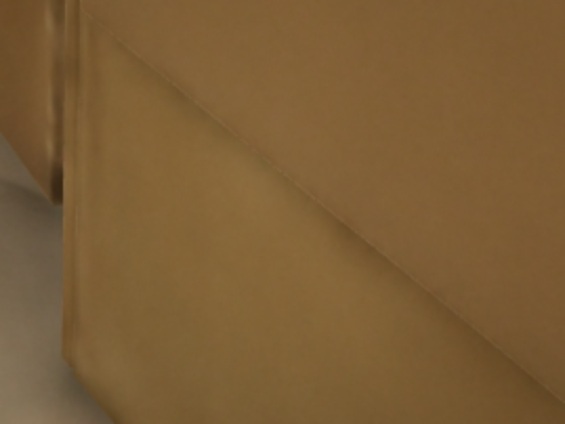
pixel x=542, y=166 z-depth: 6.9 inches
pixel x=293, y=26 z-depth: 8.2 inches
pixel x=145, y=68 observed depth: 10.2 inches
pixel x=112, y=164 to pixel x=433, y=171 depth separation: 3.3 inches
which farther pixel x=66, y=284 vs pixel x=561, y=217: Pixel x=66, y=284
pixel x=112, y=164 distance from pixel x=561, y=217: 4.8 inches
